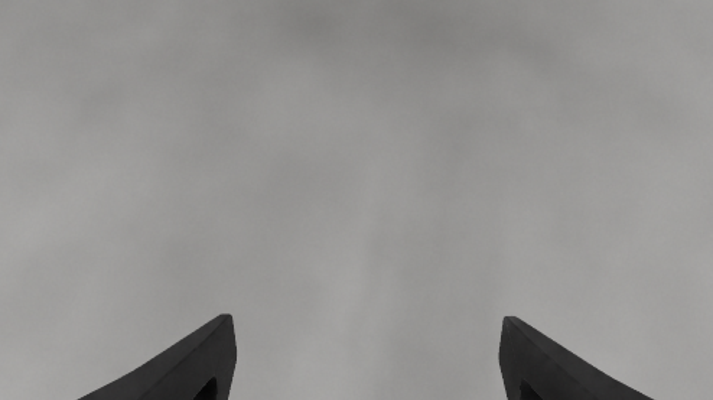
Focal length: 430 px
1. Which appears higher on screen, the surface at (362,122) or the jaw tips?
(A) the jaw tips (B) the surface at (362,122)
(B) the surface at (362,122)
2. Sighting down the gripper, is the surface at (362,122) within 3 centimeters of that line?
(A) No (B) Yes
(A) No
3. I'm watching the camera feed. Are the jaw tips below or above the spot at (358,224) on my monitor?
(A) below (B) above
(A) below
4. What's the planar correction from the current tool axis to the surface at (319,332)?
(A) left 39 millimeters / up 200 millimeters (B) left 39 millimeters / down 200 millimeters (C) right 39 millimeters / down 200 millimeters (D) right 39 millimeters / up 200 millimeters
(B) left 39 millimeters / down 200 millimeters
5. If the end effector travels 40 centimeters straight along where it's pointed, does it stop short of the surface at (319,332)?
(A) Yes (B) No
(B) No
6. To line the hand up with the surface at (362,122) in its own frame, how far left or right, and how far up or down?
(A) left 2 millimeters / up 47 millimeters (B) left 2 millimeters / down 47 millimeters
(B) left 2 millimeters / down 47 millimeters
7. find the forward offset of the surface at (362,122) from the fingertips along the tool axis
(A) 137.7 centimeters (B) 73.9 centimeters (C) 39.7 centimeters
(C) 39.7 centimeters
